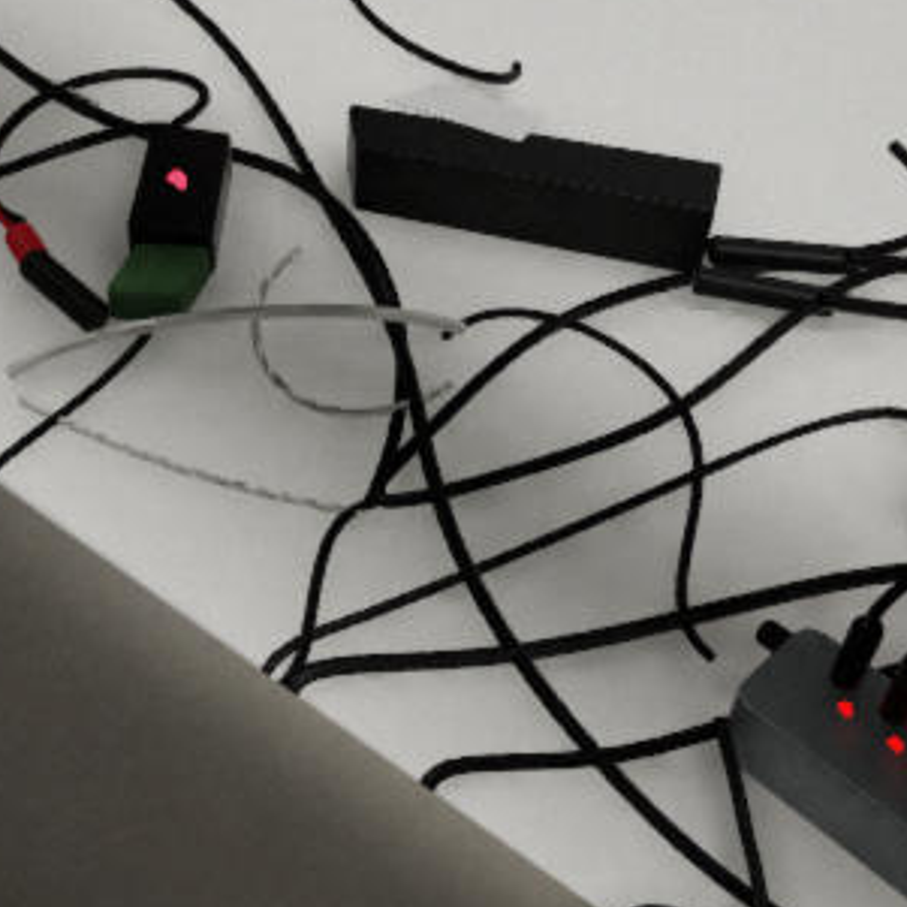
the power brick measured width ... 43mm
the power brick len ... 125mm
